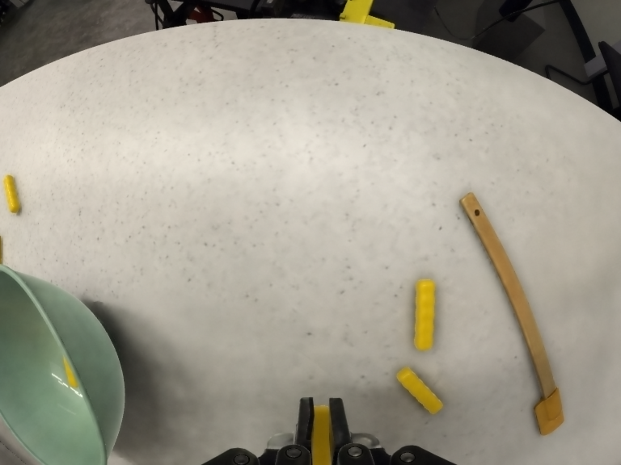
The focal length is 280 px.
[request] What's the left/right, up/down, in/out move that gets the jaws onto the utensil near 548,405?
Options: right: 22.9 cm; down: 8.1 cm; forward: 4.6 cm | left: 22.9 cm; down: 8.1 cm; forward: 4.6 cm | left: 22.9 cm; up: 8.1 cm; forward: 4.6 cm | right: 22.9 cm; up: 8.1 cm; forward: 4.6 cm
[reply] right: 22.9 cm; down: 8.1 cm; forward: 4.6 cm
